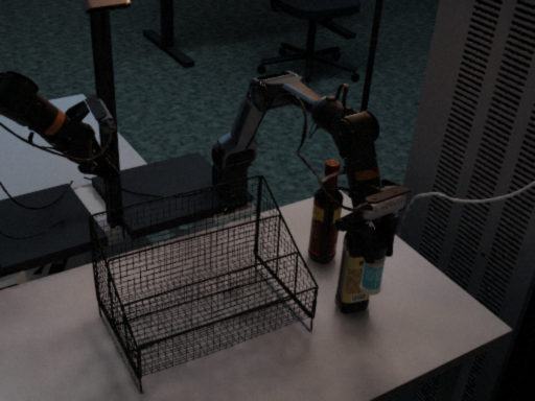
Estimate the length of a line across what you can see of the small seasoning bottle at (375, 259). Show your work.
Physical size ≈ 10.5 cm
Opposite edges: (369, 294), (379, 239)
Apparent size = √((379 − 369)² + (294 − 239)²) = 56 px
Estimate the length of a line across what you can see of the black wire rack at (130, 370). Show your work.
Physical size ≈ 39.5 cm
Opposite edges: (99, 311), (293, 239)
Apparent size = √((293 − 99)² + (311 − 239)²) = 207 px
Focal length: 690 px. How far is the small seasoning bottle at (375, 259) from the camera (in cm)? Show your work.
Distance = focal length × physical size / apparent size = 690 × 10.5 / 56 = 129.4 cm
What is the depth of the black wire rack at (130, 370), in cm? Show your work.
Distance = focal length × physical size / apparent size = 690 × 39.5 / 207 = 131.7 cm
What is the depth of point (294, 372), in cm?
127.0
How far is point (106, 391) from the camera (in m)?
1.209
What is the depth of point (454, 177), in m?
1.692
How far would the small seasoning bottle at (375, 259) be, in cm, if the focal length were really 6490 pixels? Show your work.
Distance = focal length × physical size / apparent size = 6490 × 10.5 / 56 = 1216.9 cm
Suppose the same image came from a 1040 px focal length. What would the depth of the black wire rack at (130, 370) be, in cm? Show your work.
Distance = focal length × physical size / apparent size = 1040 × 39.5 / 207 = 198.5 cm
